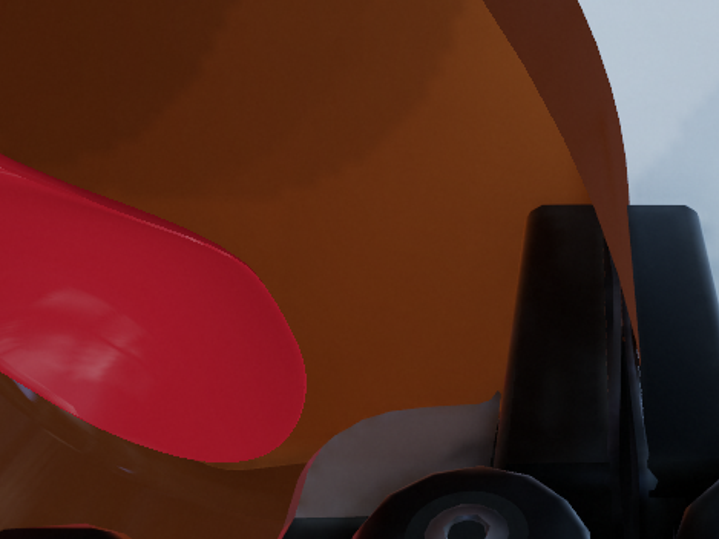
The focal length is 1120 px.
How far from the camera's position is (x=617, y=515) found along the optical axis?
0.062 m

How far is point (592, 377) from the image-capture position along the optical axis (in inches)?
2.73

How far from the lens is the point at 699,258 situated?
0.267 ft

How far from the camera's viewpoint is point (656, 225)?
0.283 feet

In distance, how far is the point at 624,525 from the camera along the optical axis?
64 mm

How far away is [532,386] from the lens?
69 millimetres

